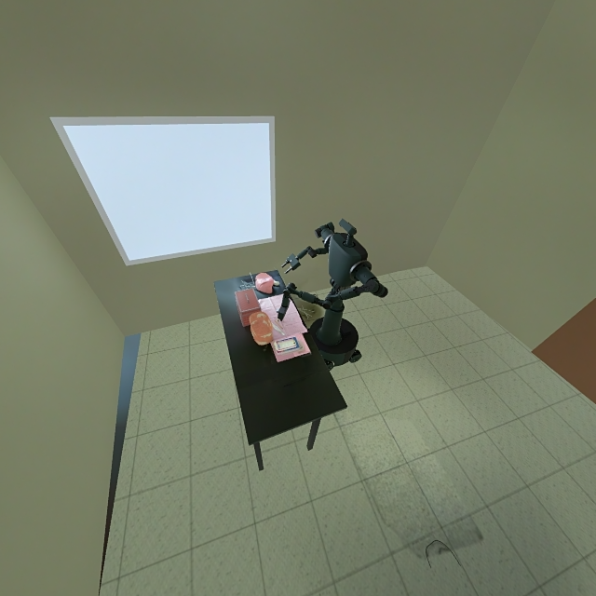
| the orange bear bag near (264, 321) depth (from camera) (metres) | 1.9 |
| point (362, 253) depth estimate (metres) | 1.7 |
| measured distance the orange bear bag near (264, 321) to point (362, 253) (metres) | 0.9 |
